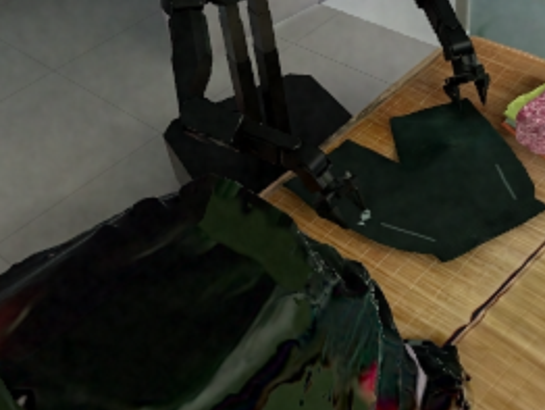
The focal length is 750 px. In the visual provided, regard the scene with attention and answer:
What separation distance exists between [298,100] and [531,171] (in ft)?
3.36

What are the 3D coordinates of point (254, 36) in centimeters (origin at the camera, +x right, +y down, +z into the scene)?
(-5.4, -52.6, 235.8)

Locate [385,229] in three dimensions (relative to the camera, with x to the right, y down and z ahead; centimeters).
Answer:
(28.4, 6.3, 186.6)

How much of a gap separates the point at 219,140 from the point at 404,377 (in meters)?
0.75

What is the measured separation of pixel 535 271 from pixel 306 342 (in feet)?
2.33

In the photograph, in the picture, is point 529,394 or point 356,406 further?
point 529,394

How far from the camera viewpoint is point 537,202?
1844 mm

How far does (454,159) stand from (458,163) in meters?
0.02

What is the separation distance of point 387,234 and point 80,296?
2.569 ft

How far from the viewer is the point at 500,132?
6.846 ft

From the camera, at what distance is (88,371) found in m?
1.29

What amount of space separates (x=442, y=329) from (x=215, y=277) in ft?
1.84

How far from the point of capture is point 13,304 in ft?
4.70

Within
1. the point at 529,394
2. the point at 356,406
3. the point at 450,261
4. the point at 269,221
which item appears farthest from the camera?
the point at 450,261

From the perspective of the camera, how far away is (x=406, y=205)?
1.92m

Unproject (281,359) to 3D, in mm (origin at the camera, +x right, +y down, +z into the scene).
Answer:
(16, 256, 1248)

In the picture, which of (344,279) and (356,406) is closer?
(356,406)

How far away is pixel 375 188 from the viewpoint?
6.489ft

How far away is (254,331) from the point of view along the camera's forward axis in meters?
1.29

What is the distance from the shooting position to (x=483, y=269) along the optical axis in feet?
5.73

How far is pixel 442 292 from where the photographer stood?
1719 mm

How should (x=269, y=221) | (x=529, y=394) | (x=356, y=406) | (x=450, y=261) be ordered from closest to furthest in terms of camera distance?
(x=356, y=406), (x=269, y=221), (x=529, y=394), (x=450, y=261)
